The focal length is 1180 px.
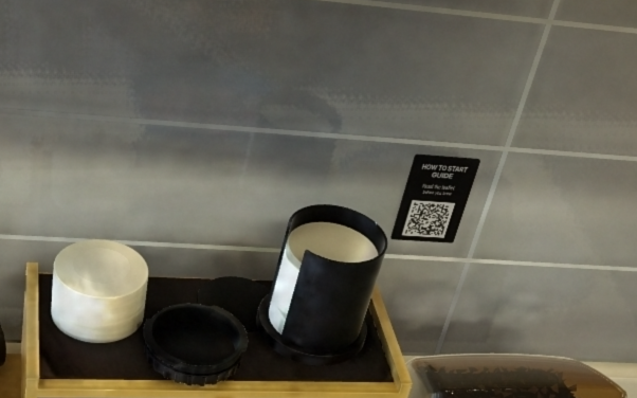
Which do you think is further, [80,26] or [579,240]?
[579,240]

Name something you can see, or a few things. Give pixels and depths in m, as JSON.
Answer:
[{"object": "black lid", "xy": [201, 341], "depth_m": 0.789}, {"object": "small white container", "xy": [105, 307], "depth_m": 0.754}, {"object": "black canister", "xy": [309, 295], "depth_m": 0.772}]

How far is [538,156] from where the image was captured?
34.49 inches

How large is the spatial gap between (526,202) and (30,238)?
369 millimetres

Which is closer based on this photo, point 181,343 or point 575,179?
point 181,343

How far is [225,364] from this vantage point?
29.82 inches

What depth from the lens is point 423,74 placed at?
818 millimetres

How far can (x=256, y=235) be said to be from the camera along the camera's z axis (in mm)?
871

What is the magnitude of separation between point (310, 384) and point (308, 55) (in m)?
0.22

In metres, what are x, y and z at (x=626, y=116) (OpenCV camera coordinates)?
(0.224, -0.059, 0.870)

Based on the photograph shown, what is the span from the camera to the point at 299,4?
77.1 centimetres

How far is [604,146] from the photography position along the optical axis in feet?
2.89

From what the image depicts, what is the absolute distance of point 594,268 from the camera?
95.0 cm

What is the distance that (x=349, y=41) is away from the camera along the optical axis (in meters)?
0.79

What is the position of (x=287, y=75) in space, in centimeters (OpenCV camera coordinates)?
(-2.1, -8.3, 79.9)

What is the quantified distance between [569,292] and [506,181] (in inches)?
5.24

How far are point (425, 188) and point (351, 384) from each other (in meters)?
0.16

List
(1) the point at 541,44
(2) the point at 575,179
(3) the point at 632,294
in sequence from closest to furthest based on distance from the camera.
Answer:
(1) the point at 541,44 → (2) the point at 575,179 → (3) the point at 632,294
